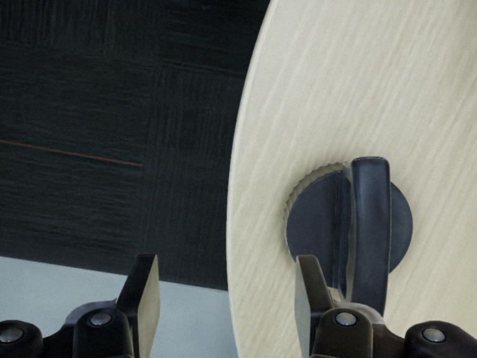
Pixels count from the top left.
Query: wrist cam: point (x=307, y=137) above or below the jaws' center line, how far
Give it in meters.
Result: 0.026 metres up
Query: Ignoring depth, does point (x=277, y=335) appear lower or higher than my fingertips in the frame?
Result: Lower
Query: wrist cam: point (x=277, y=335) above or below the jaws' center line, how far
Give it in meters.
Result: 0.095 metres down
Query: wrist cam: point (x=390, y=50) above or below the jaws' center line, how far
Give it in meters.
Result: 0.073 metres up
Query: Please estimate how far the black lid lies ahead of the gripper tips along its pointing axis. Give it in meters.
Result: 0.052 metres
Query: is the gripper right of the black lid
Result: No
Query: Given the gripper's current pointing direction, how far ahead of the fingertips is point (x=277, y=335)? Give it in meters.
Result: 0.115 metres
